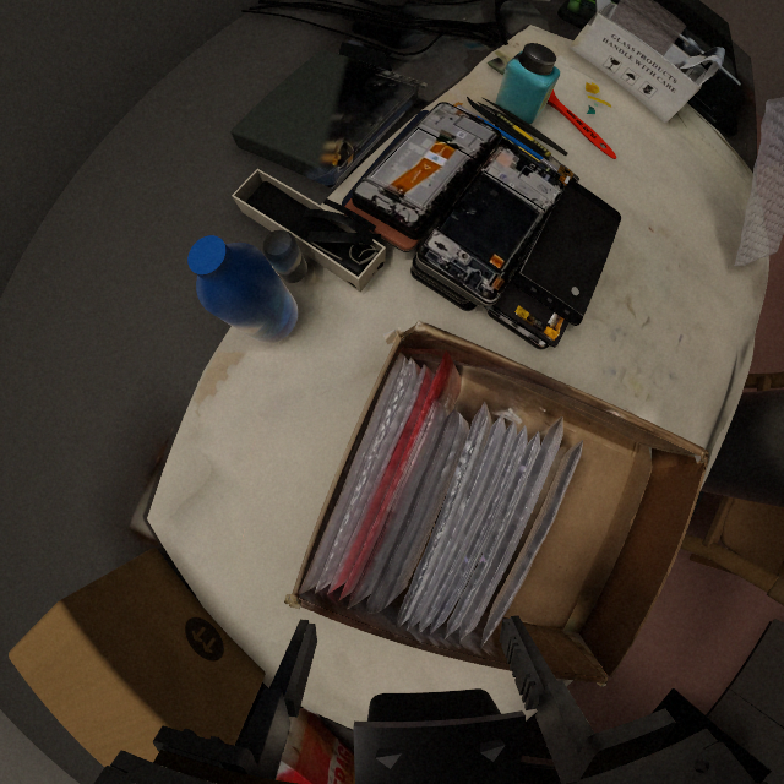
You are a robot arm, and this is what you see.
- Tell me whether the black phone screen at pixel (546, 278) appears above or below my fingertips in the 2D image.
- above
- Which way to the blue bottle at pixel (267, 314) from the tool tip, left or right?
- left
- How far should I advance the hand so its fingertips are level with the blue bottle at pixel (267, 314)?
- 12.7 cm
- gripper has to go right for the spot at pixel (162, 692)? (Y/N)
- N
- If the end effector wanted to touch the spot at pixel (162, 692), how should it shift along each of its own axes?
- left: 17.7 cm, down: 12.6 cm and forward: 4.0 cm
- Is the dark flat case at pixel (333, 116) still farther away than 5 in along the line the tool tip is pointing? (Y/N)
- Y
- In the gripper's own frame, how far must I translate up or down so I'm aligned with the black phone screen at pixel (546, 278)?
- up: 18.6 cm
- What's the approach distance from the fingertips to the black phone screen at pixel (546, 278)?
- 18.7 cm
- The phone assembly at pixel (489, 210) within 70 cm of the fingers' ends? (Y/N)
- Y
